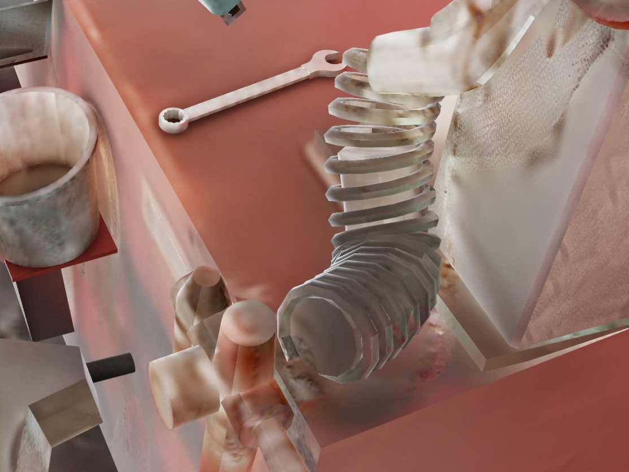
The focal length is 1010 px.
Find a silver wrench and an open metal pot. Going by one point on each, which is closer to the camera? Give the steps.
Silver wrench: at (238, 97), depth ≈ 76.9 cm
Open metal pot: at (37, 137), depth ≈ 90.0 cm
Compare the depths: 76.9 < 90.0
Answer: silver wrench
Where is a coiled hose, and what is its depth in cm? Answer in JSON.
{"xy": [362, 288], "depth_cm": 55.5}
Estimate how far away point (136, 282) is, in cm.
86.7
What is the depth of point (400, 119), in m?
0.582
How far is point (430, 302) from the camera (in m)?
0.606
